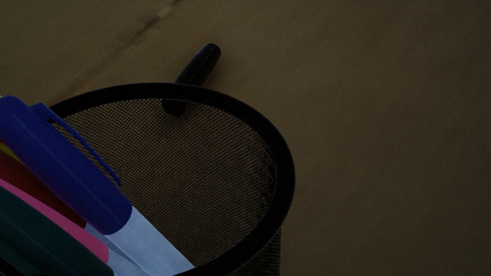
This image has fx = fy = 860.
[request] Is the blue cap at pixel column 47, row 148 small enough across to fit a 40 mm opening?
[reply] yes
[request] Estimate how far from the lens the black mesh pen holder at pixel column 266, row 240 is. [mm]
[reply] 219
